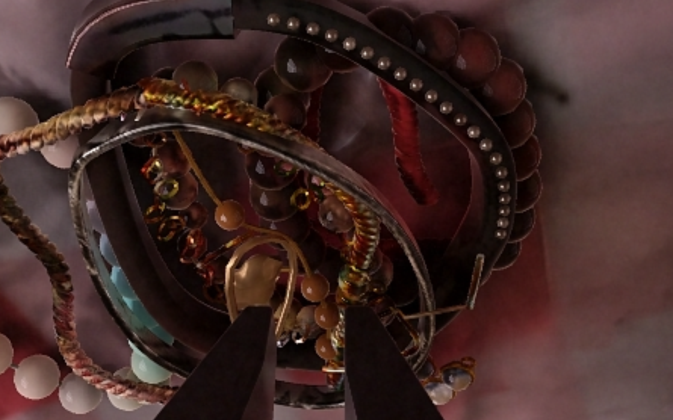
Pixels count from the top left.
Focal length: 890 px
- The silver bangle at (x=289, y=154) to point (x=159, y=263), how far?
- It's about 0.043 meters.
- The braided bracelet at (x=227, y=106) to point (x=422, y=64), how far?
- It's about 0.030 meters.
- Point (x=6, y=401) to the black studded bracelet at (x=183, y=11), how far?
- It's about 0.114 meters.
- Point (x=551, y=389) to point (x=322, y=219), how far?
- It's about 0.082 meters.
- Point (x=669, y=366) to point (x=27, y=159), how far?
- It's about 0.137 meters.
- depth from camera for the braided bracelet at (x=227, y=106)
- The camera is 0.133 meters from the braided bracelet at (x=227, y=106).
